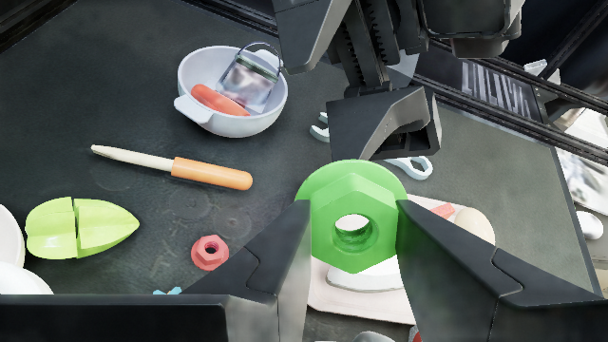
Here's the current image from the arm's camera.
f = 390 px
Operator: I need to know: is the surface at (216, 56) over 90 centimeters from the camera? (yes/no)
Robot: no
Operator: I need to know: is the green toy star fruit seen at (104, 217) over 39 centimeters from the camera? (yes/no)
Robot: no
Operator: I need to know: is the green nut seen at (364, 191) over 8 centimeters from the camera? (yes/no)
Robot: yes
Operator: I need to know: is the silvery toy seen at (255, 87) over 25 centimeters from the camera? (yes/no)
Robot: yes
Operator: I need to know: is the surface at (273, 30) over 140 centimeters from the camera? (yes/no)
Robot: no
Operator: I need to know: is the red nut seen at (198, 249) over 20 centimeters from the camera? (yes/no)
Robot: yes
